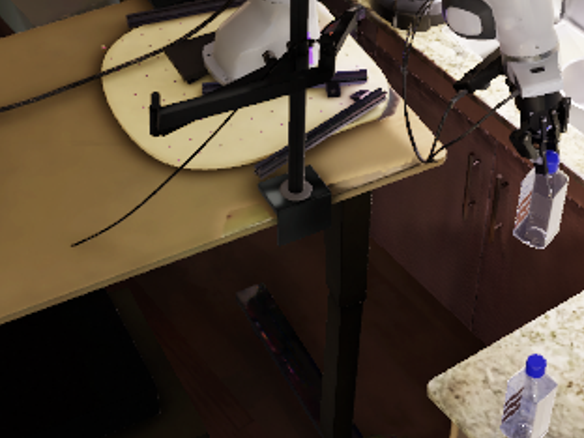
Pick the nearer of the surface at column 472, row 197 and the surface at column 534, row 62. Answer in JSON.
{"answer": "surface at column 534, row 62"}

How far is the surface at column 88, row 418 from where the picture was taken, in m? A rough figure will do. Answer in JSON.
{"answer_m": 2.7}

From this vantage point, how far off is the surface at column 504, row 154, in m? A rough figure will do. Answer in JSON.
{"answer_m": 2.9}

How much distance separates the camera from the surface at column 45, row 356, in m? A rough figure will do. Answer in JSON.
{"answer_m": 2.8}

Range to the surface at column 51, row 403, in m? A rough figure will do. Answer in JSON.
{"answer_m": 2.7}

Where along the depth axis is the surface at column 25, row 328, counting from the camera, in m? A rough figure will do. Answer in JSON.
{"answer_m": 2.8}

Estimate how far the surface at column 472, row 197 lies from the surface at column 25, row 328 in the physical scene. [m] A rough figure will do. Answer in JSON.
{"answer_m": 1.0}

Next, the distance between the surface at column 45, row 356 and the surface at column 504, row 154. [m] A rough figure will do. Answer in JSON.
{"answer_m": 1.0}

